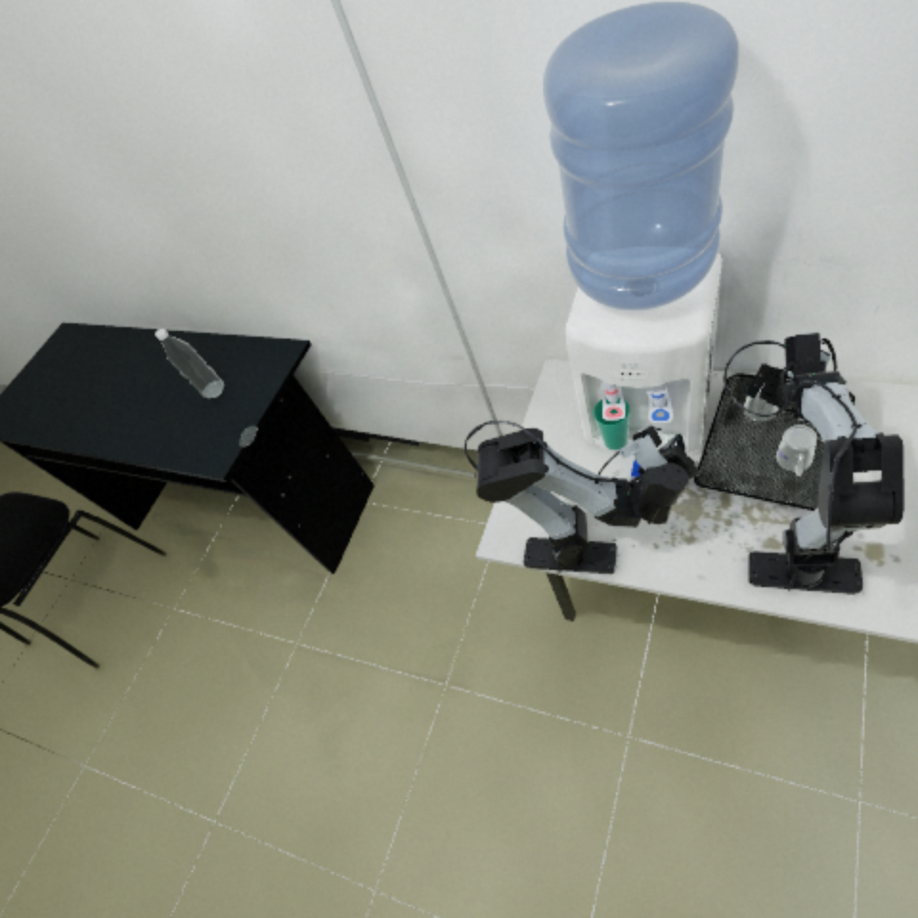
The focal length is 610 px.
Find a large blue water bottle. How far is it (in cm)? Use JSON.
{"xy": [635, 174], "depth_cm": 86.1}
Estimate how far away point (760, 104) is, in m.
0.989
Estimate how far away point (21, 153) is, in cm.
160.6
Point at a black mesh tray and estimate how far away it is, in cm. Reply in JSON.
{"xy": [813, 486], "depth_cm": 129.0}
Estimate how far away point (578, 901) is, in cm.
162.9
